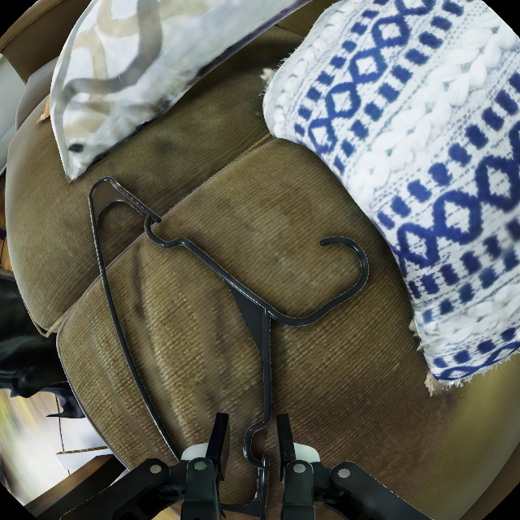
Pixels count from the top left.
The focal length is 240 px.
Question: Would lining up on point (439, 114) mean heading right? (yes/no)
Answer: Yes.

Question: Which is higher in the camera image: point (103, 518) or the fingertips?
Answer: In the camera image, the fingertips appear higher than point (103, 518).

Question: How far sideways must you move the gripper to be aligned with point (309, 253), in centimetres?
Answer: Looks like 4.8cm to the right.

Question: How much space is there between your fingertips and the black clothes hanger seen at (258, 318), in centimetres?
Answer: 8.4cm, roughly.

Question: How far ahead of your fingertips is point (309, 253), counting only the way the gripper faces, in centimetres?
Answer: Close to 9.3cm.

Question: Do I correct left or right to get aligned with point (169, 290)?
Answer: Going by the photo, left.

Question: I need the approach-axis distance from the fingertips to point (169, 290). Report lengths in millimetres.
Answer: Something like 84mm.

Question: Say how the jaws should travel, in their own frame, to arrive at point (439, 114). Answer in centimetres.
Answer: You'd move 12.9cm to the right, 19.9cm up and 0.6cm forward.

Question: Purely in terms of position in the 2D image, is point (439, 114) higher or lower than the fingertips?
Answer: Point (439, 114) is higher in the 2D image.

